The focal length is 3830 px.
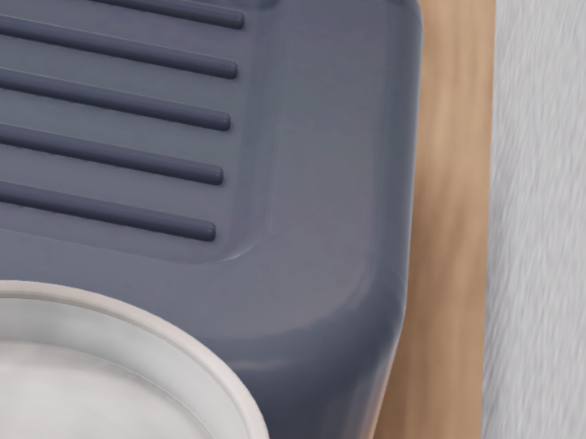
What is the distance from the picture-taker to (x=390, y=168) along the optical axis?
2.090ft

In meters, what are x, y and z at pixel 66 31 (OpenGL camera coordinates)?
(-0.039, 0.032, -0.654)

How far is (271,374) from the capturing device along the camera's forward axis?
589 mm

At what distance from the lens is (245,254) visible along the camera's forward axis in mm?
608

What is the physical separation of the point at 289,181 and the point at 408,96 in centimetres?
4.1

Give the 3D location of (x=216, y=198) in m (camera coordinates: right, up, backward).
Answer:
(-0.013, 0.003, -0.626)

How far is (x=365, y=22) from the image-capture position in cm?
67.0

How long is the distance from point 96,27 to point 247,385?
0.320 feet

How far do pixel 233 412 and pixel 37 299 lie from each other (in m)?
0.033

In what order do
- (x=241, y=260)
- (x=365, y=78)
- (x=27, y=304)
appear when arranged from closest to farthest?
(x=27, y=304)
(x=241, y=260)
(x=365, y=78)

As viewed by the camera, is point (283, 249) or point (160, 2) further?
point (160, 2)

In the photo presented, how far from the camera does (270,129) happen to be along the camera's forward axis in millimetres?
640

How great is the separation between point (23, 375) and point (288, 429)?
68 mm

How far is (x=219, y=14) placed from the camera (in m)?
0.667

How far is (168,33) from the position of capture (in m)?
0.663

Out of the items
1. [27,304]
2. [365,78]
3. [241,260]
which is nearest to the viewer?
[27,304]

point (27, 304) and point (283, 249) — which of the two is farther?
point (283, 249)

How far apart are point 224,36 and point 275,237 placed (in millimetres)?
63

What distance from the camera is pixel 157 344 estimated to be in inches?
21.25

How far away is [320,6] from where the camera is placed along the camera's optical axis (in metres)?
0.672

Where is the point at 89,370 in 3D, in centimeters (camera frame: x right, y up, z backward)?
(-2.9, -2.1, -54.3)
